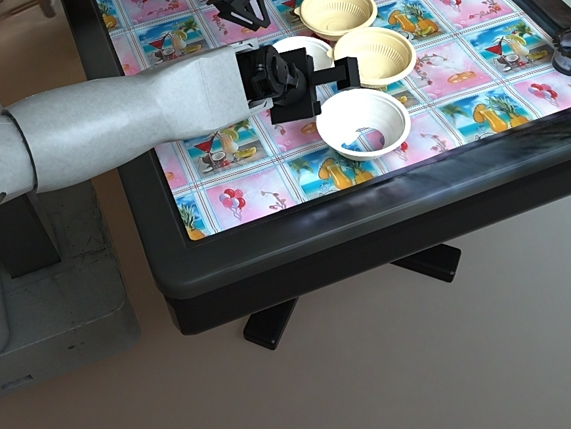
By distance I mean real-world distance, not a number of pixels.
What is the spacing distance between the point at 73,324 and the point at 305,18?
840 mm

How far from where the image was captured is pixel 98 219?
5.487ft

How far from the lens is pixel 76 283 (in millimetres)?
1564

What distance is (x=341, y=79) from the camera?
0.93 metres

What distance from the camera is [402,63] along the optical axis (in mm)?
1264

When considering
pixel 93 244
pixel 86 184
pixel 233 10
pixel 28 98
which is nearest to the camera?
pixel 28 98

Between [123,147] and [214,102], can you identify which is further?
[214,102]

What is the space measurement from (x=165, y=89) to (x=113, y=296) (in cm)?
90.6

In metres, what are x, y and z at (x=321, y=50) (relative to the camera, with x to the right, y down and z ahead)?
(0.068, -0.309, 1.270)

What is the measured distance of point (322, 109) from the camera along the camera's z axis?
3.766ft

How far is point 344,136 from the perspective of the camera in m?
1.19

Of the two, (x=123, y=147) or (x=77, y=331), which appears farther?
(x=77, y=331)

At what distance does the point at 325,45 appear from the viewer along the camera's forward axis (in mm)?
1262

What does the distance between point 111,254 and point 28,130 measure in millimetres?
983

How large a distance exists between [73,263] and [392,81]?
0.88 metres

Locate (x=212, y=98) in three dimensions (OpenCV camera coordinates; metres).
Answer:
(-0.085, -0.136, 0.778)

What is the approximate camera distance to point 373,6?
1.32 meters
